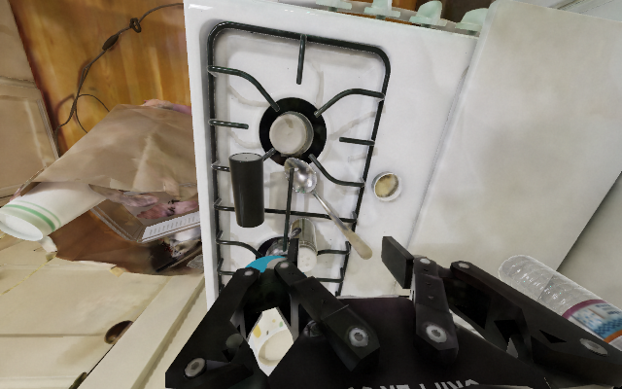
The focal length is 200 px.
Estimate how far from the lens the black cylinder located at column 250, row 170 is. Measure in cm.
The black cylinder located at column 250, row 170 sits about 22.7 cm away.
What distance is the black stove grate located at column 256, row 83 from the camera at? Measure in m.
About 0.231 m.
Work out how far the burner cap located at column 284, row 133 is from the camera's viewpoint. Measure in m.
0.288 m, roughly.
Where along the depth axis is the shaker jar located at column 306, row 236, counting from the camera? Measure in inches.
11.5 in from the camera.
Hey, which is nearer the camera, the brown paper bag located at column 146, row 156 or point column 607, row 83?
Closer: point column 607, row 83
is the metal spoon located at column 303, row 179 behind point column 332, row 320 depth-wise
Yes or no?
yes
